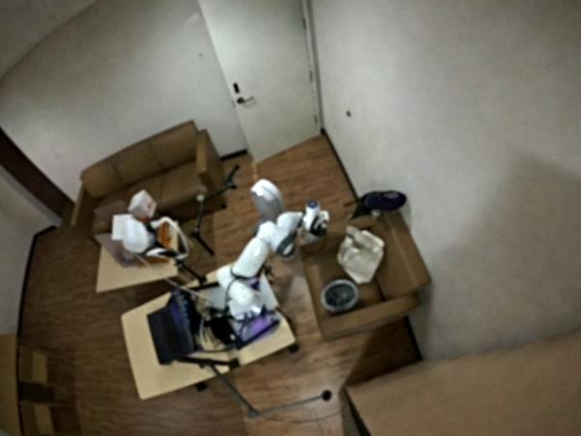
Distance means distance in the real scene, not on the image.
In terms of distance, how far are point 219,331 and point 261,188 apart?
3.134ft

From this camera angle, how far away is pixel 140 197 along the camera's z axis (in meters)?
2.219

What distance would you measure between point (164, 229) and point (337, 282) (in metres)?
1.619

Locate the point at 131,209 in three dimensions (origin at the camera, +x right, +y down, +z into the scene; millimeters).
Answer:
(-1467, -84, 2171)

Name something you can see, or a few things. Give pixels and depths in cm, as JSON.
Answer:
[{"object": "white carton", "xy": [137, 210], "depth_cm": 221.6}, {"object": "laptop", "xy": [167, 329], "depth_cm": 149.1}, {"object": "cream tote bag", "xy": [365, 248], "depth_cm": 189.1}]

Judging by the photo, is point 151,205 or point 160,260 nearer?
point 160,260

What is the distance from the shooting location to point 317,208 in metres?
1.620

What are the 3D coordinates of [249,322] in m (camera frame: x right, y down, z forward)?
(-0.249, 0.636, 1.531)

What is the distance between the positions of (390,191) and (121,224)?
7.467 ft

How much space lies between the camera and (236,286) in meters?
1.260

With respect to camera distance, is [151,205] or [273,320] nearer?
[273,320]

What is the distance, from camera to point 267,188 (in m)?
1.756

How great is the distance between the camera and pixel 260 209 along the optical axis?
2.035 metres

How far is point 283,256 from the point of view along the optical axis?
8.278 feet

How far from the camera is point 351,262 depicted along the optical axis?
5.935ft

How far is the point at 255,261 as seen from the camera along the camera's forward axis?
4.023 ft

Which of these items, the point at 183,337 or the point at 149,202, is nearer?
the point at 183,337

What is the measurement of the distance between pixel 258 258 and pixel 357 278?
944 mm
